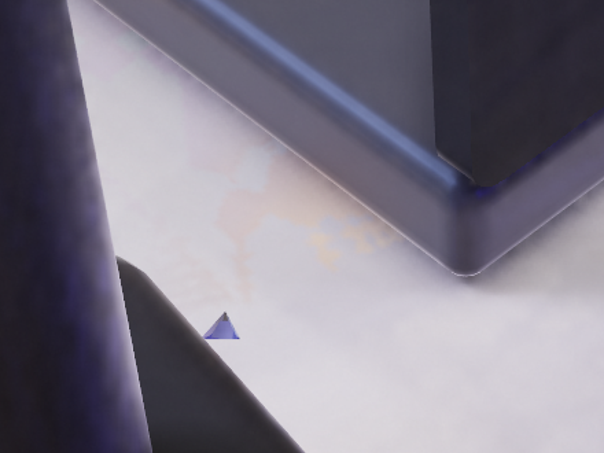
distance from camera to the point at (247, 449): 30.7 cm
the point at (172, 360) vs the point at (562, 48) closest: The point at (172, 360)
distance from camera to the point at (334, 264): 39.7 cm
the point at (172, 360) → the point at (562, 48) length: 8.2 cm
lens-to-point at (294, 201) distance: 40.6 cm
